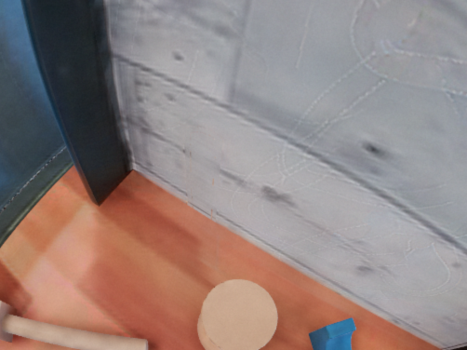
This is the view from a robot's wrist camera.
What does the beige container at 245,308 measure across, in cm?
4.0 centimeters
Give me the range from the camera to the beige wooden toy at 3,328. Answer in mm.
Somewhere near 135 millimeters.
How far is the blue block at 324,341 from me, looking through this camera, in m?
It's about 0.182 meters away.
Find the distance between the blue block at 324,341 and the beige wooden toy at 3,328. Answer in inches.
I get 8.7 inches.
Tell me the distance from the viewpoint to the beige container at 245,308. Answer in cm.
It's about 15.4 centimeters away.
